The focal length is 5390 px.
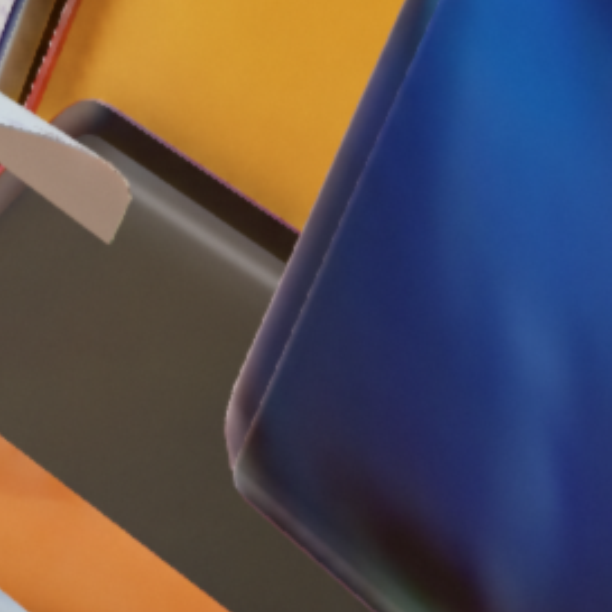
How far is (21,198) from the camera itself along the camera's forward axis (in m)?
1.13

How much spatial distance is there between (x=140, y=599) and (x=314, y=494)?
263mm

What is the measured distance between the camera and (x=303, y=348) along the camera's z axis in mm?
930

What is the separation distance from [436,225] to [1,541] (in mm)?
262

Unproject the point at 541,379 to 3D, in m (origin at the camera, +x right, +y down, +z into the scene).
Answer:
(0.038, 0.012, 0.880)

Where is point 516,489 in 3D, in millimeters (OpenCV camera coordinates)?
(34, 30, 879)

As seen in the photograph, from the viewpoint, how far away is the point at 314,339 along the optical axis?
928 mm

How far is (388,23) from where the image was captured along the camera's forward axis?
108.4cm

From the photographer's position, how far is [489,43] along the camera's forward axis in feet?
2.98

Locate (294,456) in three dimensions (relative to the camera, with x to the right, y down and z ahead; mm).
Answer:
(-2, 26, 926)

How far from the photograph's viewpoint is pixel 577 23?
2.927ft

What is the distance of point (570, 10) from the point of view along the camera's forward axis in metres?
0.89

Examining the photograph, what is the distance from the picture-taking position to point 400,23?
3.075 ft

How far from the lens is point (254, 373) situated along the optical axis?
3.108 feet
